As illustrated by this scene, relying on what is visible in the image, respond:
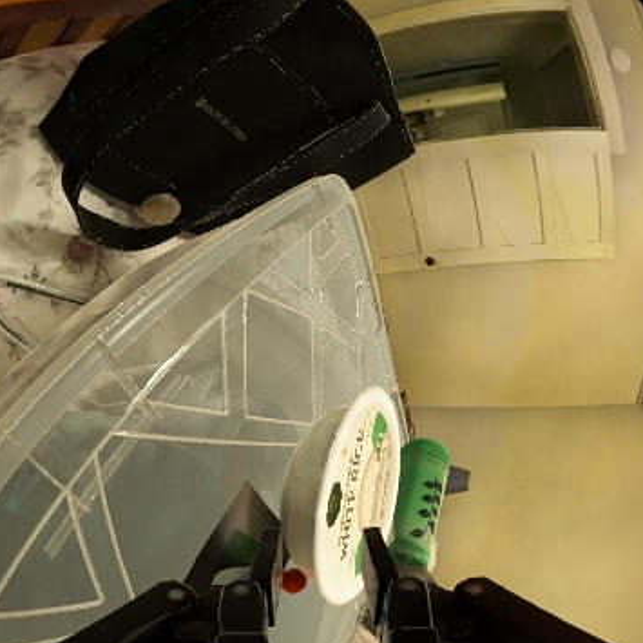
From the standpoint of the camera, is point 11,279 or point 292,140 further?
point 292,140

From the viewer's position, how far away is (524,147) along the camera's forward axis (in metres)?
1.338

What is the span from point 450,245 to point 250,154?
165.9 cm

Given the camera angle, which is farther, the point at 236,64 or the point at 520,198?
the point at 520,198

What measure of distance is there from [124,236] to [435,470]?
1.352 feet

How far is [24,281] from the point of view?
23.9cm

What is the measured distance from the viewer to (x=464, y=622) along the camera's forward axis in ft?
0.193

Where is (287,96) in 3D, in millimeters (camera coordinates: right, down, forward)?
(-36, -252, 316)

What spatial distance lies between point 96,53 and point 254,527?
0.461 m

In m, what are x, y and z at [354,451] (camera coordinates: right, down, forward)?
(0.018, 0.072, 0.175)

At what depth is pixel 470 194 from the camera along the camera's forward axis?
1.601 m

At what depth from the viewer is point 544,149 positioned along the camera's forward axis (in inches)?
50.97

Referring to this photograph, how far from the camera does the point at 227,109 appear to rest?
0.997 ft

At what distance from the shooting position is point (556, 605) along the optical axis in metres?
0.930

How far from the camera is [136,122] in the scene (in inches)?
7.35

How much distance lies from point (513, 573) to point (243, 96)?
2.096 meters

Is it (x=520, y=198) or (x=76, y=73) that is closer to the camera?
(x=76, y=73)
